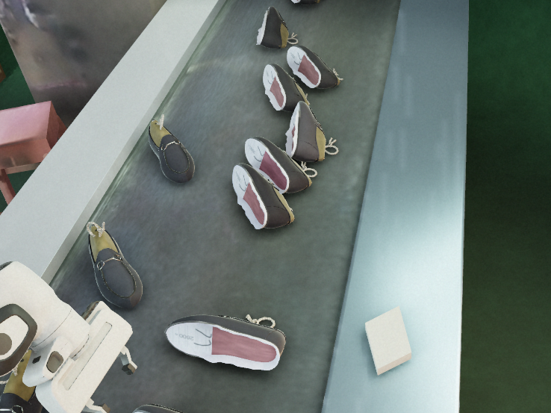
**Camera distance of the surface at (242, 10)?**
It's 2.43 m away.

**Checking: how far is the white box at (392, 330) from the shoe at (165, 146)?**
They're about 0.81 m apart.

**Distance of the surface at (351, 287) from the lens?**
Roughly 1.33 m.

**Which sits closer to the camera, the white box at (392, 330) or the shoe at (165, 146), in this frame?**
The white box is the nearer one.

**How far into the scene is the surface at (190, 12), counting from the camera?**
I'd say 2.39 m.

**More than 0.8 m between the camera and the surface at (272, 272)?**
Yes

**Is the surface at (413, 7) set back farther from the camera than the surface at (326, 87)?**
Yes

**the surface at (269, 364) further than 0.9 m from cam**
Yes

